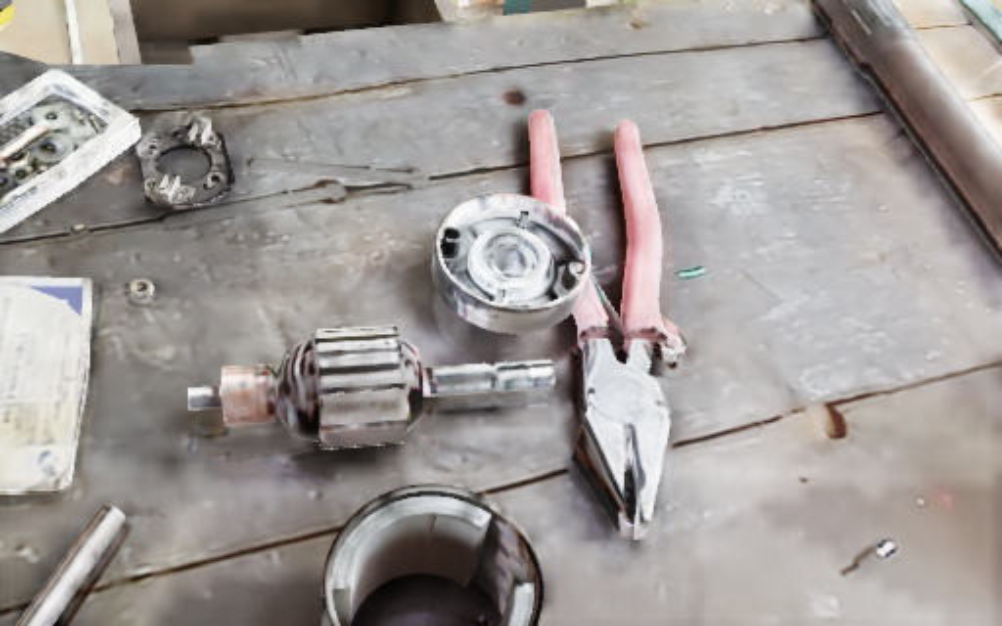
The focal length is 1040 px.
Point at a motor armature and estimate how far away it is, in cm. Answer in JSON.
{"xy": [386, 392], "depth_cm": 32.9}
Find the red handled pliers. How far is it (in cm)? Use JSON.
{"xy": [627, 388], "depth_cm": 37.0}
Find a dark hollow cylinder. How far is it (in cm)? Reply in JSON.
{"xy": [449, 535], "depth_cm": 30.4}
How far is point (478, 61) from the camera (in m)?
0.496
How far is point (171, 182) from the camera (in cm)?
40.8
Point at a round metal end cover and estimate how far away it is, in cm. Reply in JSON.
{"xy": [531, 272], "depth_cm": 38.3}
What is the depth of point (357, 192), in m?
0.431
